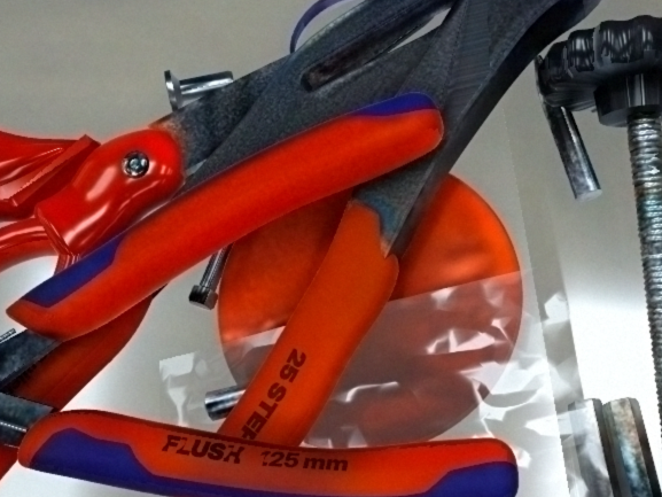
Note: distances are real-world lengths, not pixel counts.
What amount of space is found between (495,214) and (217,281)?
5.9 centimetres

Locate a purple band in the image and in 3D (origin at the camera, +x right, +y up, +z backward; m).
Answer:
(333, 0), at (0.001, 0.055, -0.253)

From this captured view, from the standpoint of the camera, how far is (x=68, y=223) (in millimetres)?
237

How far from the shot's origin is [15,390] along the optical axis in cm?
22.2

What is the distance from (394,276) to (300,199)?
0.023 m

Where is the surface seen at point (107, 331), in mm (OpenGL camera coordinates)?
(-44, -16, -223)

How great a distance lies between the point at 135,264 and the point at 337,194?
0.047 m

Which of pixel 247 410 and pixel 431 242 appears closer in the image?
pixel 247 410

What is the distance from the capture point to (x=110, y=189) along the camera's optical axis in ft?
0.780

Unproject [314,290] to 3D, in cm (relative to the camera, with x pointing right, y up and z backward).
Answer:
(-0.3, -0.8, -21.2)

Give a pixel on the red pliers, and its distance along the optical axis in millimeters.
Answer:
(329, 160), 207 millimeters

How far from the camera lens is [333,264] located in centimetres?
21.3

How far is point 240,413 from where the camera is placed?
0.207m

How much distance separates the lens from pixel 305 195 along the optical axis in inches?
8.32

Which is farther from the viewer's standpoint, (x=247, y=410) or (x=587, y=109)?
(x=587, y=109)

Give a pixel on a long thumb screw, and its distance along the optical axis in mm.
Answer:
(645, 62), 203 mm

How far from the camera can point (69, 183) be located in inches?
9.79

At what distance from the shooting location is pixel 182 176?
0.241 m
